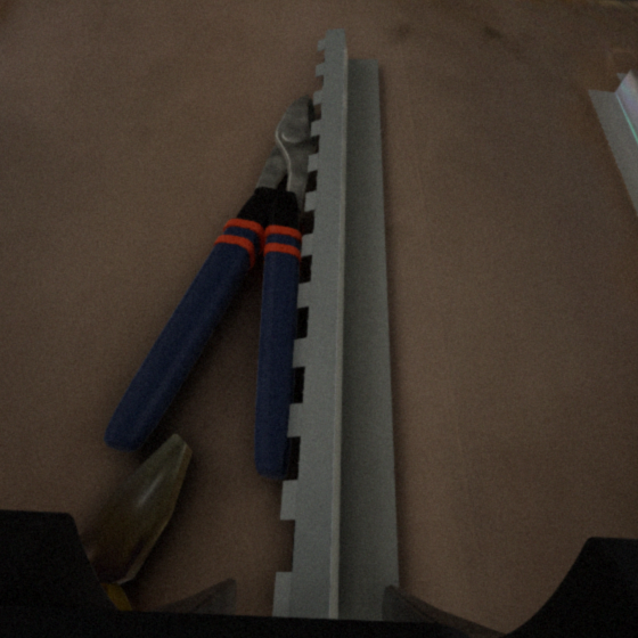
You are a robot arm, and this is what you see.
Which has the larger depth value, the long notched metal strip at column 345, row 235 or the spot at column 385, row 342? the long notched metal strip at column 345, row 235
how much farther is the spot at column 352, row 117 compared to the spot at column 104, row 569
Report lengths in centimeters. around 16.4 centimeters
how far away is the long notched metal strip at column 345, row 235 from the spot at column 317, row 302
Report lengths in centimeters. around 6.6 centimeters
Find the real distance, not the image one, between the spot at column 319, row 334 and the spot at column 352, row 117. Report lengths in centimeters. around 18.7 centimeters
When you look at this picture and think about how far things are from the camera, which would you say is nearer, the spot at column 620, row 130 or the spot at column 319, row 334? the spot at column 319, row 334
